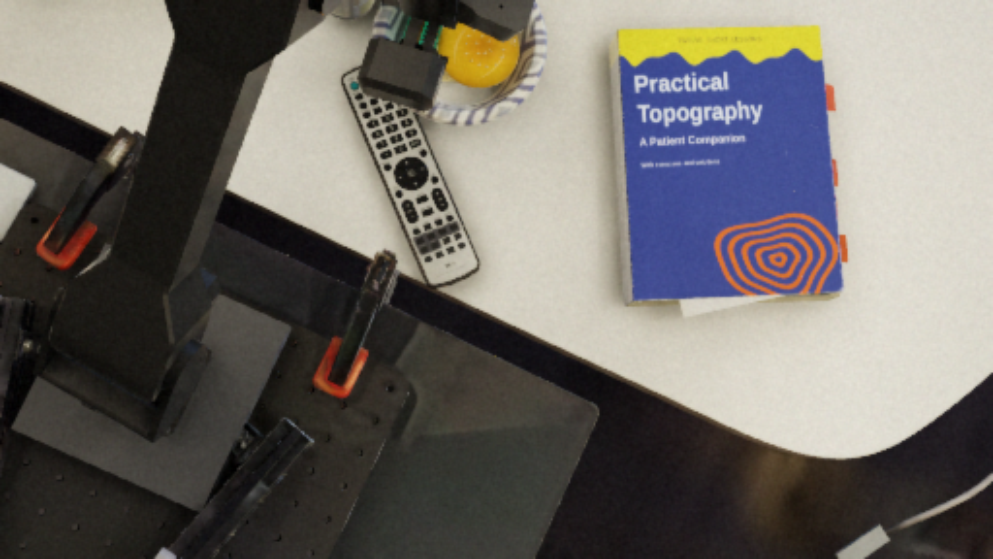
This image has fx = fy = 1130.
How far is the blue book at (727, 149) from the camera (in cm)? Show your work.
True size: about 23.9 cm
Edge pixels: (721, 27), (736, 296)
Size in pixels = sqrt((736 - 721)^2 + (296 - 27)^2) = 269 px
Depth = focal length * true size / size in pixels = 1130 * 23.9 / 269 = 100.4 cm
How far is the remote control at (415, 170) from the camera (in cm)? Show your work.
True size: about 4.9 cm
Edge pixels: (384, 184), (436, 162)
Size in pixels = sqrt((436 - 384)^2 + (184 - 162)^2) = 56 px
Depth = focal length * true size / size in pixels = 1130 * 4.9 / 56 = 98.9 cm
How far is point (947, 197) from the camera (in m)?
1.034
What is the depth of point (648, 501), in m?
1.719
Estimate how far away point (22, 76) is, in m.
0.977
